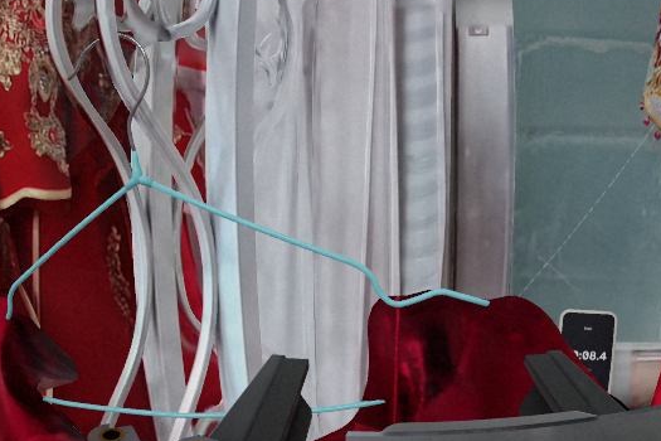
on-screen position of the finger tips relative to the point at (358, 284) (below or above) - below
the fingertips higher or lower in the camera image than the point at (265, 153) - lower
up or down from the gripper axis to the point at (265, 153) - up
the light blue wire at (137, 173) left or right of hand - left
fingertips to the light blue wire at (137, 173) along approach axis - 3 inches
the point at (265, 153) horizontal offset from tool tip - 6 inches to the left
